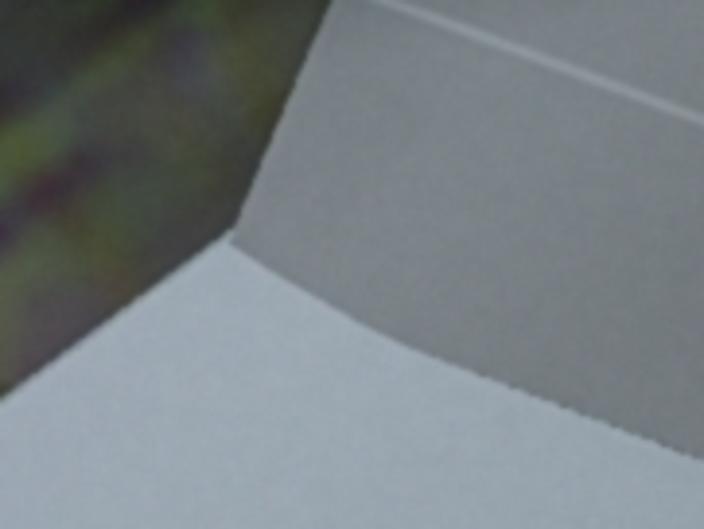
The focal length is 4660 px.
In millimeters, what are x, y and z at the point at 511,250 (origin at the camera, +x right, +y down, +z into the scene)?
(18, -2, 523)

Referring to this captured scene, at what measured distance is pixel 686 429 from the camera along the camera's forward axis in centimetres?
51.6

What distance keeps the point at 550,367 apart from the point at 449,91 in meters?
0.034

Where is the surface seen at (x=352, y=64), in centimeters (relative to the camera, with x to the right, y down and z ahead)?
(0.0, -2.3, 53.0)

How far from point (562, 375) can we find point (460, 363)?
1.1 centimetres

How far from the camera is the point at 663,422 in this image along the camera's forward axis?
51.6 cm

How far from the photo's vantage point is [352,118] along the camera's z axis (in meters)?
0.528

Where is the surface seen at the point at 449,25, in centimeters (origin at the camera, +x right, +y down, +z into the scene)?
(1.1, -2.7, 53.1)

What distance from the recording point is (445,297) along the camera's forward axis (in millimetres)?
522

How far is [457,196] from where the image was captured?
0.525m

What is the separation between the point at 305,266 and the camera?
1.722 ft

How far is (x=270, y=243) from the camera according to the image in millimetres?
526

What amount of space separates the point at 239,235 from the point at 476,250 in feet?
0.089

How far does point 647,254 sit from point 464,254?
2.0 cm

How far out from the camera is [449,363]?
0.520 meters

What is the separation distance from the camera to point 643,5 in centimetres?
53.1
